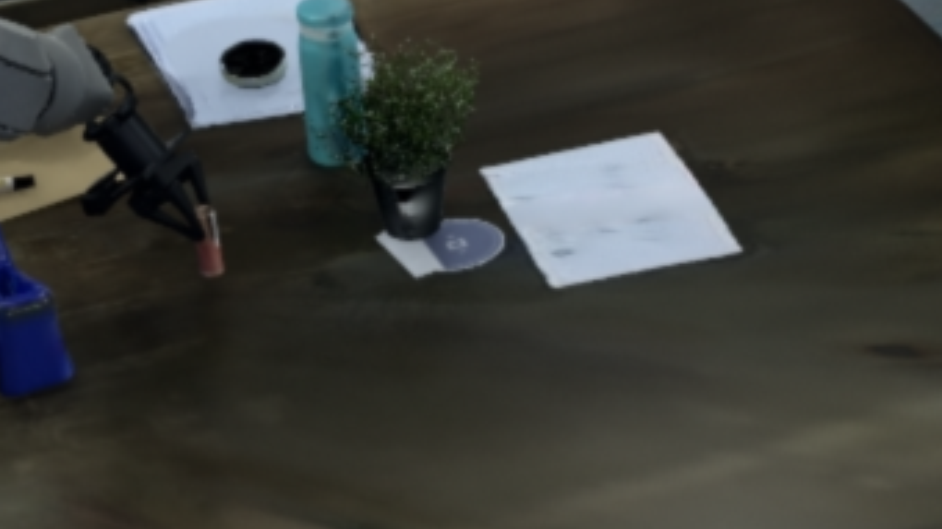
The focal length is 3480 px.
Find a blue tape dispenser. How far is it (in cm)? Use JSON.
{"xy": [6, 297], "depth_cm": 380.5}
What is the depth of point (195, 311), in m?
3.824
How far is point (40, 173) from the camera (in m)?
4.077
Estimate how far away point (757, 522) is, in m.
3.463
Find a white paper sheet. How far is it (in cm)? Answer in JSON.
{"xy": [563, 198], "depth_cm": 399.3}
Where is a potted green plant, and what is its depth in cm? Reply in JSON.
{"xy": [400, 173], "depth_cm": 384.4}
